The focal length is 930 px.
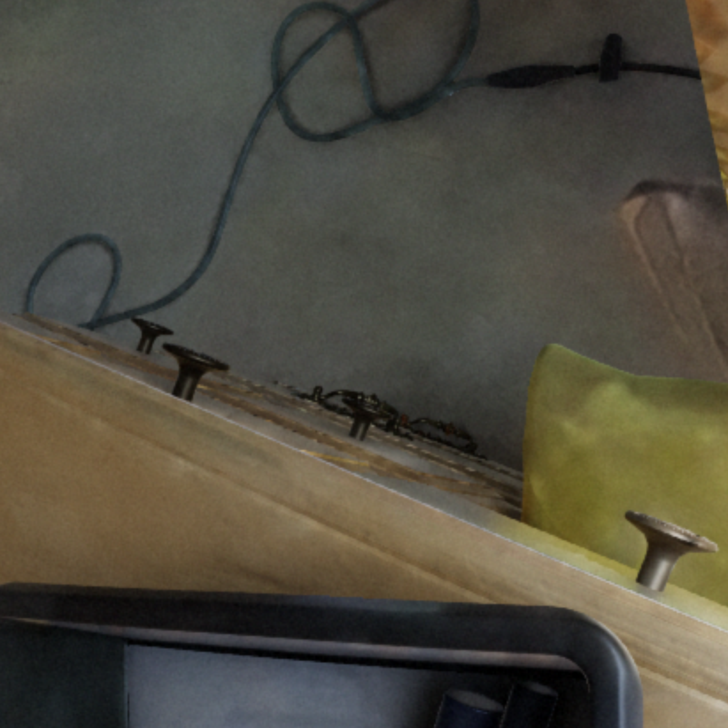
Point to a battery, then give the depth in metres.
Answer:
[535, 707], 0.186 metres

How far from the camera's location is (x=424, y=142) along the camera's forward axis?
1.157m

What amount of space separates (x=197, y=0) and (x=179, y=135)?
245mm

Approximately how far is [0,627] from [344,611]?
108 millimetres

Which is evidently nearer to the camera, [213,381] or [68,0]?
[213,381]

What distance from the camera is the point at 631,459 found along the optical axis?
45.7 centimetres

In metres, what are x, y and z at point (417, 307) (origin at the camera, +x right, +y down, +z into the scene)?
(0.062, -0.068, 1.112)

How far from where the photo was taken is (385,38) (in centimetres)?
122.3

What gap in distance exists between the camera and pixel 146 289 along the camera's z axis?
1326 millimetres

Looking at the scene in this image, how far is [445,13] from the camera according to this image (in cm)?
118.7

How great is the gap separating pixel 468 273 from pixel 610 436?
637mm

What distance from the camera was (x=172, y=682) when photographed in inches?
9.63

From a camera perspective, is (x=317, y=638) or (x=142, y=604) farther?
(x=142, y=604)

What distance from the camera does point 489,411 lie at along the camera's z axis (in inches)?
41.01

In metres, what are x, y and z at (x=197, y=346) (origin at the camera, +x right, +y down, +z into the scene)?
(-0.227, -0.028, 1.259)

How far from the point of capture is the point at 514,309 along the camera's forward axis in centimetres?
105.3

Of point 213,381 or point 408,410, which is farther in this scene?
point 408,410

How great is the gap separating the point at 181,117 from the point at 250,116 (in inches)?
5.20
